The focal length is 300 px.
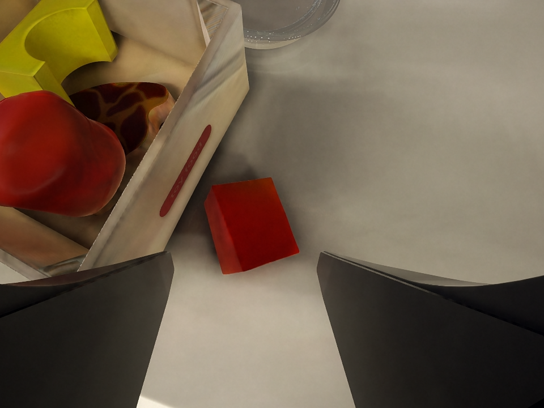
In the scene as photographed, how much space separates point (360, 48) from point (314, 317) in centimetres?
16.0

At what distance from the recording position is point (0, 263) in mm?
164

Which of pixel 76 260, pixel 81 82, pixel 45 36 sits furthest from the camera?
pixel 81 82

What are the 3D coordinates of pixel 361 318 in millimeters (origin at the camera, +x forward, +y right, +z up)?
(86, 24, -31)

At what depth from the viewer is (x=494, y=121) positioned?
18.5 centimetres

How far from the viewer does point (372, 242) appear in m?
0.172

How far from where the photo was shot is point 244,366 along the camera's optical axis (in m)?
0.160

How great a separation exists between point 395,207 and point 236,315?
0.348 ft

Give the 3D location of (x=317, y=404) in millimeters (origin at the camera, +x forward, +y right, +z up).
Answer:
(158, 23, -103)

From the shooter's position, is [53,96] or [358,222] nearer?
[53,96]

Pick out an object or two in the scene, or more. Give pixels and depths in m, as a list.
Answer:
- red block (246, 229): 0.136 m

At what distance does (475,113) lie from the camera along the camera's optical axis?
0.186m

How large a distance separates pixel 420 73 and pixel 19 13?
0.234m

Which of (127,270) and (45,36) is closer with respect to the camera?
(127,270)

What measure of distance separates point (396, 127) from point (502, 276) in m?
0.096

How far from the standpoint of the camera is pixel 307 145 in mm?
180

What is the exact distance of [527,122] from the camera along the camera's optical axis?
0.185 m

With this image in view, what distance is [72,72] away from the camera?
17.9cm
